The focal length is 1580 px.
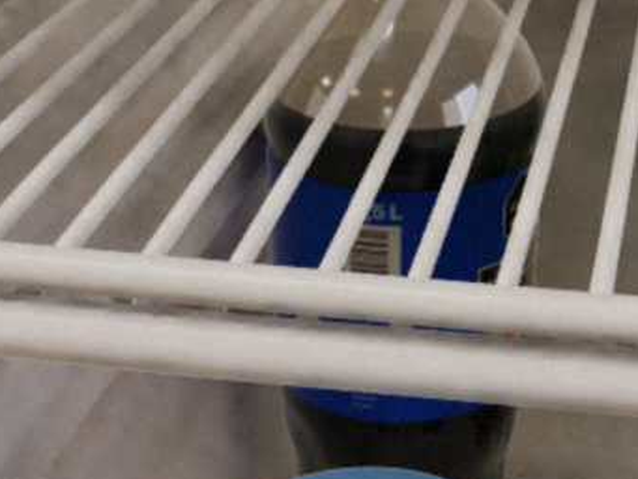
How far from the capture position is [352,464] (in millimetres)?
498

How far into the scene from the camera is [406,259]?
1.497ft

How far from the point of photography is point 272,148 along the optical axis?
0.472 meters

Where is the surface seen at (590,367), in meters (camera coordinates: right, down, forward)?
(0.028, 0.013, 0.159)

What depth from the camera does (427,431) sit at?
48.7 centimetres

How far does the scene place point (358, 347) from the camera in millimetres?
165

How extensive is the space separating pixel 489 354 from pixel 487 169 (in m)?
0.291

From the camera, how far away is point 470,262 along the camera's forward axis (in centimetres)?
46.1

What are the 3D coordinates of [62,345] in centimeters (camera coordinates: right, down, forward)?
(-2.7, 1.1, 17.2)

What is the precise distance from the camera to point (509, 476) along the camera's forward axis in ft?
2.269

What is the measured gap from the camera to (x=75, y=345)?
17.2cm

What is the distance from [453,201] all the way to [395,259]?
10.48 inches

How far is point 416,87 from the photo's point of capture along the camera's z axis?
22.2cm

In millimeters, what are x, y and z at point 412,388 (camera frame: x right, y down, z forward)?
(10, 15, 164)
